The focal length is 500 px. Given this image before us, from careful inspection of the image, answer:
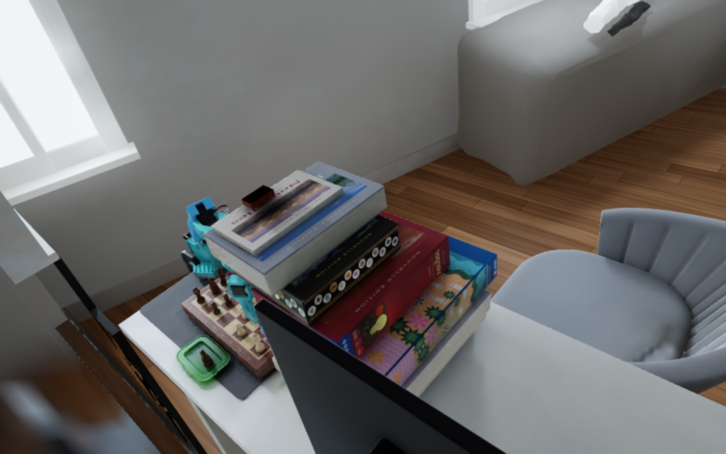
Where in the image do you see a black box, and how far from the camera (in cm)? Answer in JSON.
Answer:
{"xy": [377, 243], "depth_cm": 74.1}

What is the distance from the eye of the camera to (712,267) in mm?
1239

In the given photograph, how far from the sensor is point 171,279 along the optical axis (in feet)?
7.729

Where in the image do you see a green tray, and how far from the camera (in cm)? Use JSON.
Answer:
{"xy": [192, 350], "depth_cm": 99.1}

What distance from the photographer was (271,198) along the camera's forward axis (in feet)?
2.540

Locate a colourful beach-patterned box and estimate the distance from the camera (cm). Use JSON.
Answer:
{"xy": [461, 294], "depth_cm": 78.5}

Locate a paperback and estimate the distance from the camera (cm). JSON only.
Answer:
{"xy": [264, 223], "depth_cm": 72.2}

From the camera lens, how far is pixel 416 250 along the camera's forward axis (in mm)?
784

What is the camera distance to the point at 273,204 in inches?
29.88

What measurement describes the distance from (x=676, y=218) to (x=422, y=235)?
0.872 m

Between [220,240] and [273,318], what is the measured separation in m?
0.296

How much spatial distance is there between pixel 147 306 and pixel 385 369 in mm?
673

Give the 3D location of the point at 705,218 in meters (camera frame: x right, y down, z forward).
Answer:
(0.865, -0.021, 1.253)

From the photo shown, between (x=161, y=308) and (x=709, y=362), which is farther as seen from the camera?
(x=161, y=308)

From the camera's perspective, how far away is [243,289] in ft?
2.881

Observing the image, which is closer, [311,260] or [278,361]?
[278,361]

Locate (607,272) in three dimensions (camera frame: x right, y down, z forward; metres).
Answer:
(0.682, 0.128, 1.385)

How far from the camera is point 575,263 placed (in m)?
1.432

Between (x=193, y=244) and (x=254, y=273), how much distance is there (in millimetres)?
535

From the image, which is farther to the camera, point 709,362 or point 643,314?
point 643,314

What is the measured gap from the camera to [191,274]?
1.185m

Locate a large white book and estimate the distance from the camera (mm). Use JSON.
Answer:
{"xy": [479, 309], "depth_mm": 832}
